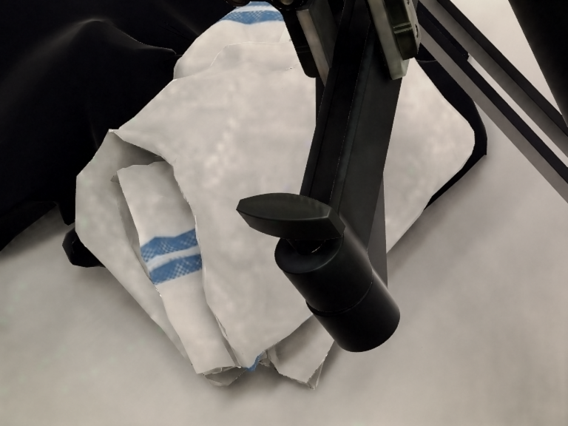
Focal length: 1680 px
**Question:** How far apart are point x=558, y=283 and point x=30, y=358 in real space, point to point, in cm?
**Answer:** 31.1 centimeters

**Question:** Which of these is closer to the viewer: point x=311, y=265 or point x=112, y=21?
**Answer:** point x=311, y=265

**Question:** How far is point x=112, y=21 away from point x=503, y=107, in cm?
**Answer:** 39.2 centimeters

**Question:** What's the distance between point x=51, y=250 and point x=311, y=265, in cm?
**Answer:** 45.8 centimeters

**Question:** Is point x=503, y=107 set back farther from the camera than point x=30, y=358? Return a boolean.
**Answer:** false

